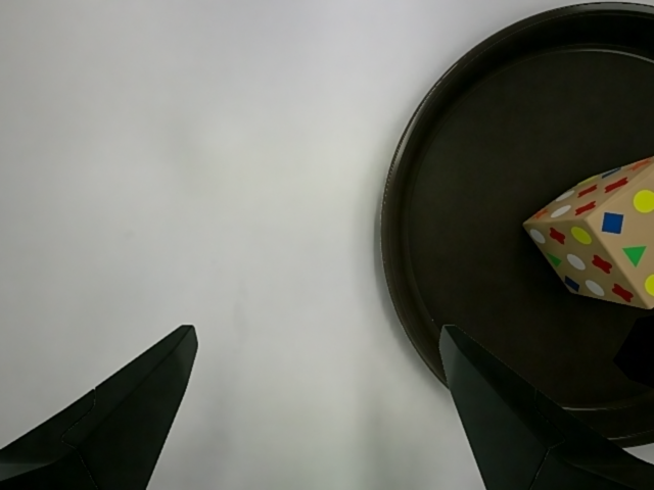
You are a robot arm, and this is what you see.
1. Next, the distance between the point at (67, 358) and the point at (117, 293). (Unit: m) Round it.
Approx. 0.06 metres.
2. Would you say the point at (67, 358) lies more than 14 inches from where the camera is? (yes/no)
No.
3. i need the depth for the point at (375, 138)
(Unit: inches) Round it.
Approx. 9 inches.
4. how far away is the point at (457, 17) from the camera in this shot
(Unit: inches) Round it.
Approx. 9 inches.
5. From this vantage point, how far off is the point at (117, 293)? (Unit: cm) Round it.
Approx. 23 centimetres.
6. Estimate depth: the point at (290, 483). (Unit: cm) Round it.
Approx. 23 centimetres.
